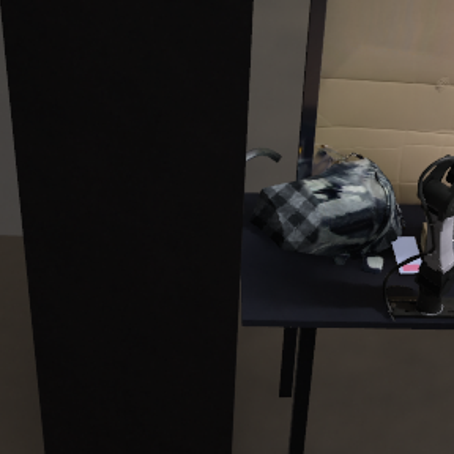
How long is the checked bag at pixel 342,221 at its longest point, in metres? Roughly is fine.

About 0.4 m

Tell me the distance from the viewpoint to the checked bag at pixel 342,221. Give it in metres. Roughly is fine.

About 3.2 m

how wide is the checked bag at pixel 342,221, more than 0.6 m?

No

